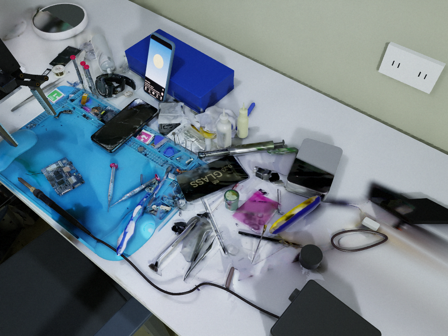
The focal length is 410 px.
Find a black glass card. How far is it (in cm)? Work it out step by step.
Location: (230, 173)
Endpoints: (181, 189), (240, 165)
Apparent size = sqrt((240 - 181)^2 + (189 - 165)^2) = 64 px
True size: about 14.7 cm
Distance from the camera = focal length * true size / apparent size = 410 * 14.7 / 64 = 94.2 cm
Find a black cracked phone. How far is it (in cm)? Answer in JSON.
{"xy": [110, 141], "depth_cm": 94.4}
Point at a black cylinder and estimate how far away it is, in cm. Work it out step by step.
Location: (307, 257)
Endpoints: (306, 269), (314, 245)
Apparent size = sqrt((314 - 306)^2 + (269 - 245)^2) = 25 px
True size: about 4.8 cm
Distance from the camera = focal length * true size / apparent size = 410 * 4.8 / 25 = 78.7 cm
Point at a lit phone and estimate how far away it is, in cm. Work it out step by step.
Location: (165, 56)
Endpoints: (154, 98), (163, 36)
Apparent size = sqrt((163 - 154)^2 + (98 - 36)^2) = 63 px
True size: about 16.2 cm
Distance from the camera = focal length * true size / apparent size = 410 * 16.2 / 63 = 105.4 cm
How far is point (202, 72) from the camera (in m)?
1.02
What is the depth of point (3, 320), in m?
1.01
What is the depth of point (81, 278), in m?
1.08
